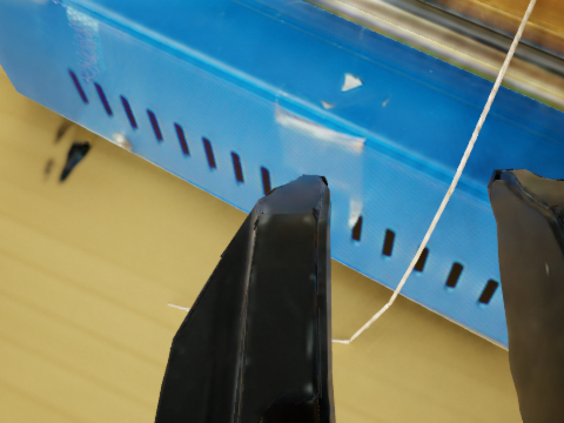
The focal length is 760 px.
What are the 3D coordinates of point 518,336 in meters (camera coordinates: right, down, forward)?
(0.029, 0.015, 0.092)

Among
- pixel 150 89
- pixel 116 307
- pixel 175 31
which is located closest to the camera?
pixel 175 31

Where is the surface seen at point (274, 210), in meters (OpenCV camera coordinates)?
(-0.001, 0.000, 0.084)

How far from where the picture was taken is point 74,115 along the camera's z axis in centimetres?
26.5

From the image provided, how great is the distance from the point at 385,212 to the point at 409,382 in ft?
0.206

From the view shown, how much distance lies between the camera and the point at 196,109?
0.681 feet

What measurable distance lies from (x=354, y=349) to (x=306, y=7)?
10.6cm

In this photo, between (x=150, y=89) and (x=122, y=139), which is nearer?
(x=150, y=89)

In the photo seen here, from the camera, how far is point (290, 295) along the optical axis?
2.76 inches

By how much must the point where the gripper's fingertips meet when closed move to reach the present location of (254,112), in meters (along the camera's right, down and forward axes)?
(-0.025, -0.021, 0.080)

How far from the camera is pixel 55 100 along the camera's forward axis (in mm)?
263

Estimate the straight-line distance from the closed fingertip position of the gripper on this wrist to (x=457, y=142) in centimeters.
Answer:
6.4

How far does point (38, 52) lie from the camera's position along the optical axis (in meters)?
0.235

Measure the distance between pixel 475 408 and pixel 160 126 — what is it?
12.7 cm

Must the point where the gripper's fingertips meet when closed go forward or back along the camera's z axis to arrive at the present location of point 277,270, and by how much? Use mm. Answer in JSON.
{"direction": "back", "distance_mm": 38}

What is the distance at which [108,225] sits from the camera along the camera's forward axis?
25.9 centimetres

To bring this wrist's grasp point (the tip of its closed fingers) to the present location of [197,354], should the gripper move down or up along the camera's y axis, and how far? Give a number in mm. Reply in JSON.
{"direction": "down", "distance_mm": 18}

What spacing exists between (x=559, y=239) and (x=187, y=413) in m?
0.040

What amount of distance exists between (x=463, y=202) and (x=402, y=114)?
0.081ft

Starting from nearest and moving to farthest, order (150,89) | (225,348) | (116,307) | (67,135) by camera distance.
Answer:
(225,348)
(150,89)
(116,307)
(67,135)

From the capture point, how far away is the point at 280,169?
210 mm

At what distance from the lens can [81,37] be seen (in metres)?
0.209

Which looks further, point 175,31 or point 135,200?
point 135,200

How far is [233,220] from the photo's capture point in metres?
0.258

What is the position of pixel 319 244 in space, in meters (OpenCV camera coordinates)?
(0.004, 0.003, 0.077)

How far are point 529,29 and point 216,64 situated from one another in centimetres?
7.3

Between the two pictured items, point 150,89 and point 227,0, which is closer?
point 227,0
